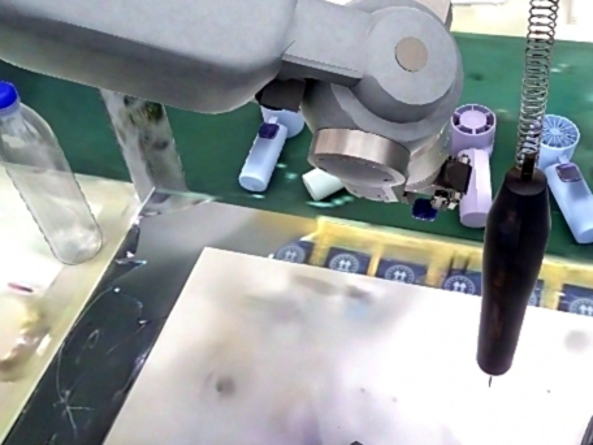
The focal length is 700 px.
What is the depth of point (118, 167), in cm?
93.1
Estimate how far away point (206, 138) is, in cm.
94.9
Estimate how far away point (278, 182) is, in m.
0.873
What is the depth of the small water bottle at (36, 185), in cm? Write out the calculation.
Actual size ≈ 5.7 cm
Opposite edges: (19, 194), (70, 169)
Size in pixels = √((70 − 19)² + (194 − 169)²) = 57 px
Depth = focal length × actual size ÷ size in pixels = 700 × 5.7 ÷ 57 = 70.0 cm
